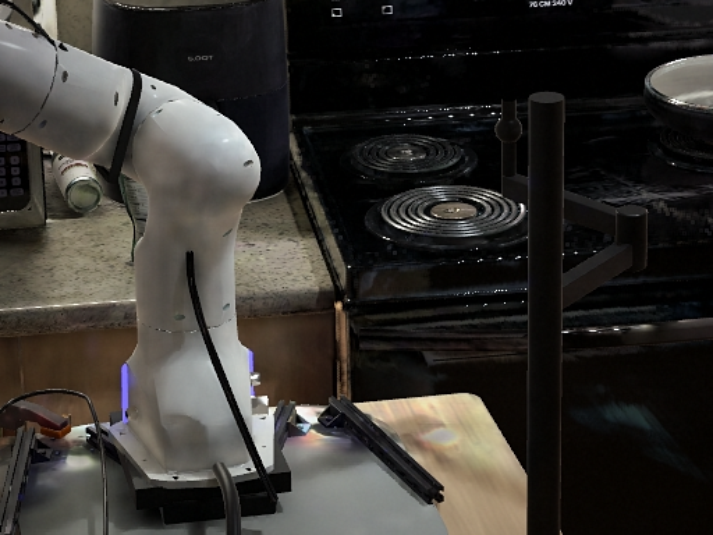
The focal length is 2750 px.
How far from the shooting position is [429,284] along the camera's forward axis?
342.3cm

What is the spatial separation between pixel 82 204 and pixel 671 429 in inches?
34.12

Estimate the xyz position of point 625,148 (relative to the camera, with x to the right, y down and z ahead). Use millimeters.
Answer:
(375, -166, 3833)

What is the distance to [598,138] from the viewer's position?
387.4 centimetres

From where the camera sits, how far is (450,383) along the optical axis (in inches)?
136.87

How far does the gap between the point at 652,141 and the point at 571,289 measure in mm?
1061

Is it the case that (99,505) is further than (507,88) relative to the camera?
No

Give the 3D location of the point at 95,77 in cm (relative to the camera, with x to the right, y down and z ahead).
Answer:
(-27.1, -19.7, 285.9)

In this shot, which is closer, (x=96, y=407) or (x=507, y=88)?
(x=96, y=407)

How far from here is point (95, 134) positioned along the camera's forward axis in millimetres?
2865

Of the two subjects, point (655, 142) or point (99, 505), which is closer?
point (99, 505)

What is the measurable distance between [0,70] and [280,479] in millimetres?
548

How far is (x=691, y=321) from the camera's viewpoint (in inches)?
135.09

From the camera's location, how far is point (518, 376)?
11.440 feet

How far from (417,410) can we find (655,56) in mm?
926

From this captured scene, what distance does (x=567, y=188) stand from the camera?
145.11 inches

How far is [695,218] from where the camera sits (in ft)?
11.722
